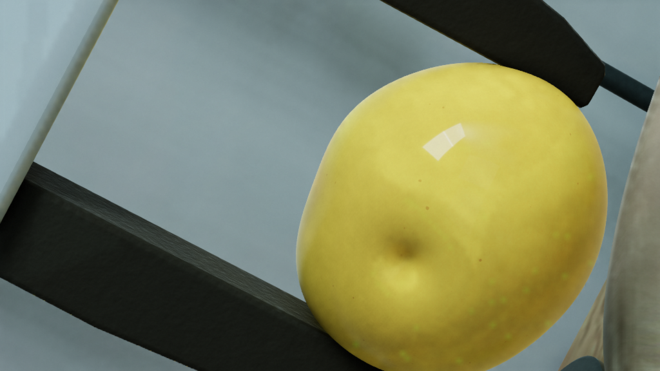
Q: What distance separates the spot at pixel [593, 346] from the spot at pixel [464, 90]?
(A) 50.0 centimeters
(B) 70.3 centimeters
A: A
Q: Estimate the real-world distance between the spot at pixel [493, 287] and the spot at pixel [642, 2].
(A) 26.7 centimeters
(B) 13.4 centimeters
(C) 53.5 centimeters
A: C
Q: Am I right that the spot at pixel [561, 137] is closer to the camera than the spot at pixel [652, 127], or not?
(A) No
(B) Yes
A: B
